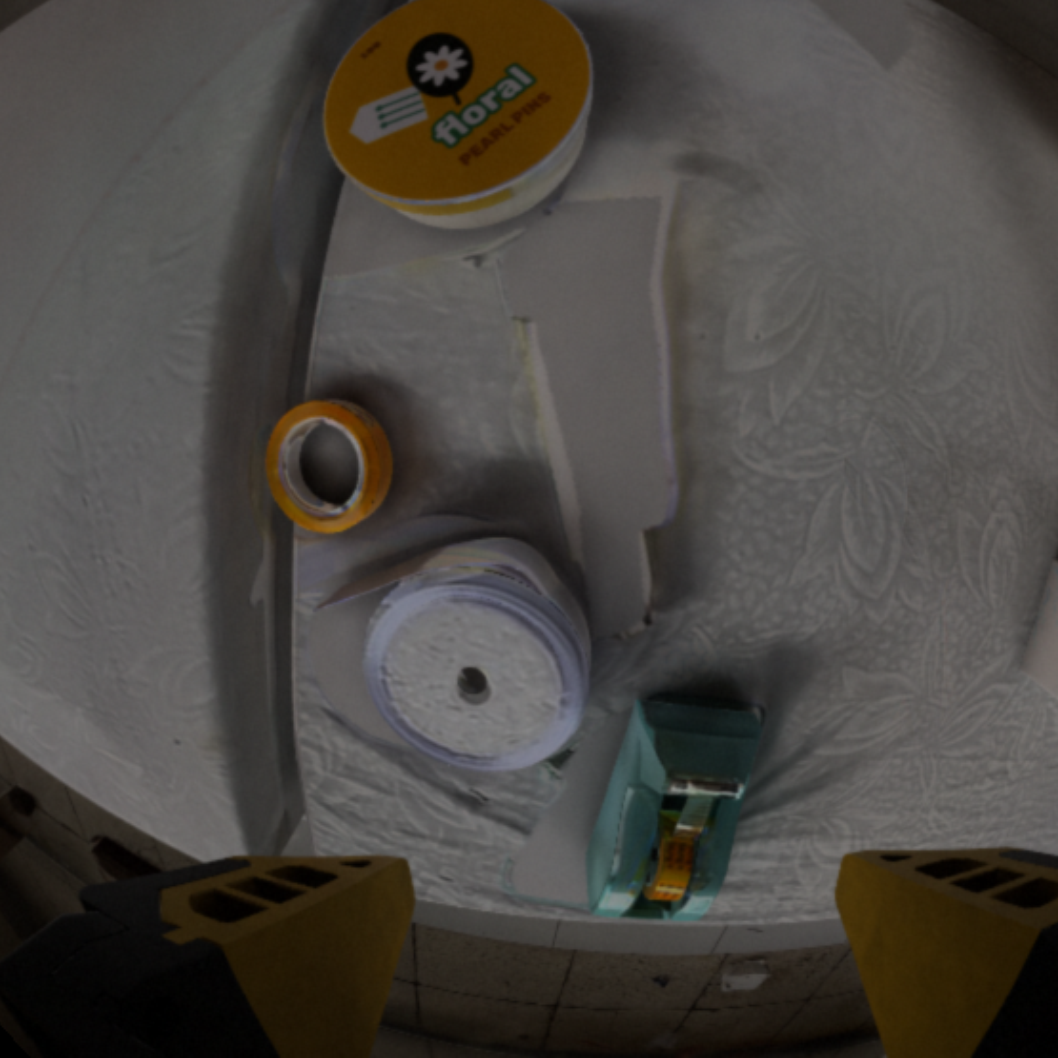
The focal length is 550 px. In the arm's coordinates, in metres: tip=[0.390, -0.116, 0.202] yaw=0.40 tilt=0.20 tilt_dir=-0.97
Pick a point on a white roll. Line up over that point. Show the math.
White roll: pixel (490, 685)
Spot straight below the gripper: (607, 652)
Gap right in the image ≈ -0.042 m
Gap up in the image ≈ 0.001 m
Image right, in the arm's axes = (cos(yaw), sin(yaw)) = (cos(0.40), sin(0.40)) = (0.921, 0.389)
Image up, in the arm's axes = (-sin(yaw), cos(yaw)) = (-0.389, 0.921)
Move = gap right × image right + gap up × image up = -0.042 × (0.921, 0.389) + 0.001 × (-0.389, 0.921) = (-0.039, -0.015) m
Target = tip + move = (0.390, -0.116) + (-0.039, -0.015) = (0.351, -0.131) m
Length of the move = √((-0.039)² + (-0.015)²) = 0.042 m
Lined up before moving (within 0.02 m)? 0.042 ≥ 0.02, so no
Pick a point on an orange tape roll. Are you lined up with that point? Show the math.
Orange tape roll: pixel (279, 467)
Spot straight below the gripper: (607, 652)
Gap right in the image ≈ -0.121 m
Gap up in the image ≈ 0.077 m
Image right, in the arm's axes = (cos(yaw), sin(yaw)) = (cos(0.40), sin(0.40)) = (0.921, 0.389)
Image up, in the arm's axes = (-sin(yaw), cos(yaw)) = (-0.389, 0.921)
Move = gap right × image right + gap up × image up = -0.121 × (0.921, 0.389) + 0.077 × (-0.389, 0.921) = (-0.141, 0.024) m
Target = tip + move = (0.390, -0.116) + (-0.141, 0.024) = (0.249, -0.092) m
Length of the move = √((-0.141)² + 0.024²) = 0.143 m
Lined up (within 0.02 m)? 0.143 ≥ 0.02, so no
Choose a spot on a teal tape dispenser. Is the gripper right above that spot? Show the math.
Teal tape dispenser: pixel (660, 843)
Spot straight below the gripper: (607, 652)
Gap right in the image ≈ 0.020 m
Gap up in the image ≈ -0.071 m
Image right, in the arm's axes = (cos(yaw), sin(yaw)) = (cos(0.40), sin(0.40)) = (0.921, 0.389)
Image up, in the arm's axes = (-sin(yaw), cos(yaw)) = (-0.389, 0.921)
Move = gap right × image right + gap up × image up = 0.020 × (0.921, 0.389) + (-0.071) × (-0.389, 0.921) = (0.046, -0.058) m
Target = tip + move = (0.390, -0.116) + (0.046, -0.058) = (0.436, -0.174) m
Length of the move = √(0.046² + (-0.058)²) = 0.074 m
Lined up (within 0.02 m)? 0.074 ≥ 0.02, so no
